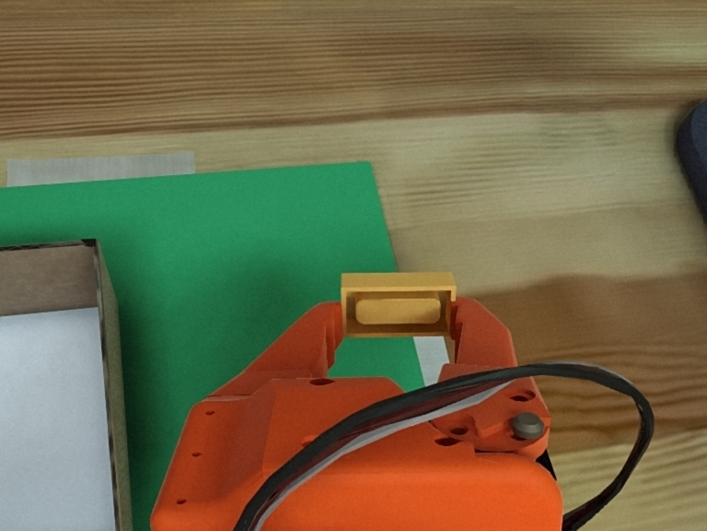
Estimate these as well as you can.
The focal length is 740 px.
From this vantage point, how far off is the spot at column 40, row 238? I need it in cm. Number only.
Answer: 30.1
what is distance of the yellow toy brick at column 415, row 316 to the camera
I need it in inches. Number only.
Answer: 8.1
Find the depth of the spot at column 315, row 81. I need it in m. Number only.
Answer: 0.373
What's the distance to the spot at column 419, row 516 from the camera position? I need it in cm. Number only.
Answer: 11.4
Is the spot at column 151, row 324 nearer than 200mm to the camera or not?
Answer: No
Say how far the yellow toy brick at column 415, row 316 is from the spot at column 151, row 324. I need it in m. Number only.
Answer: 0.131
